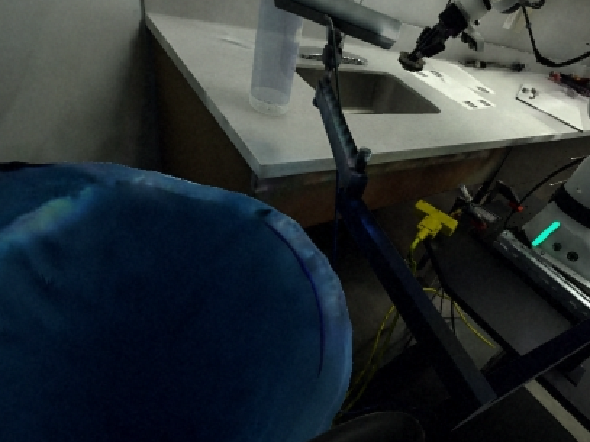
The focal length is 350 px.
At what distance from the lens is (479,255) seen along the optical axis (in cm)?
71.2

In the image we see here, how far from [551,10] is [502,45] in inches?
14.10

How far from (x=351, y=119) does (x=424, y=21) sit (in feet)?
2.79

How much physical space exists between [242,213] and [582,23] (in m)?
2.46

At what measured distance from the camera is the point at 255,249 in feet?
1.82

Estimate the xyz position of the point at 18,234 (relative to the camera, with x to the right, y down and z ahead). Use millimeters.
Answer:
(-330, 20, 559)

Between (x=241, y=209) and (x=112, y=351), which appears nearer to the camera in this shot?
(x=241, y=209)

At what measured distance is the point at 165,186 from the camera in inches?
21.99

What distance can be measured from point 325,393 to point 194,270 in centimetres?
35.2

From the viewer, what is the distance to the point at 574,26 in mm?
1740

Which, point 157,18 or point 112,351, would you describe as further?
point 157,18

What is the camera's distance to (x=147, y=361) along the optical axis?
79.0cm

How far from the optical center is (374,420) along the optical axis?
9.76 inches

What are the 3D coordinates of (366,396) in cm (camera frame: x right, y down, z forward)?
(24.8, 57.5, 109.4)

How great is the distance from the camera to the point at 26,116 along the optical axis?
0.79 metres

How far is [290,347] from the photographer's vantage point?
47.0 cm

